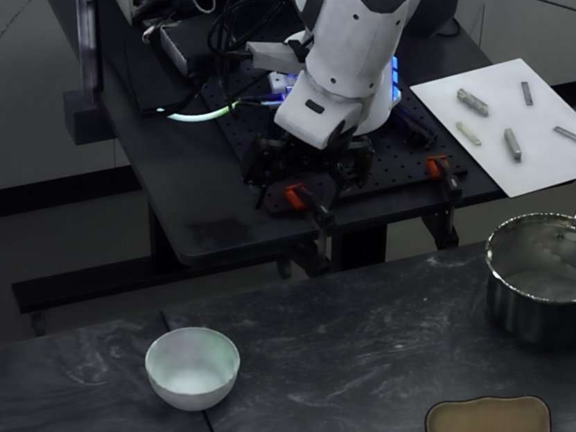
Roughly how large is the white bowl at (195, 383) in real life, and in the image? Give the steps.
Real span ≈ 11.6 cm
Opposite edges: (146, 353), (234, 382)
Apparent span = √((234 - 146)² + (382 - 353)²) = 93 px
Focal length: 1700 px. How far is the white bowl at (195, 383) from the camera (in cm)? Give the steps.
Depth = focal length · real span / apparent span = 1700 · 11.6 / 93 = 212.0 cm
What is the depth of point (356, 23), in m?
1.76
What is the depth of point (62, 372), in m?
2.12
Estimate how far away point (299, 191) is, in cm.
235.0
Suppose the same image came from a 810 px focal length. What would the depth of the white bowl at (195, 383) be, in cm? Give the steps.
Depth = focal length · real span / apparent span = 810 · 11.6 / 93 = 101.0 cm
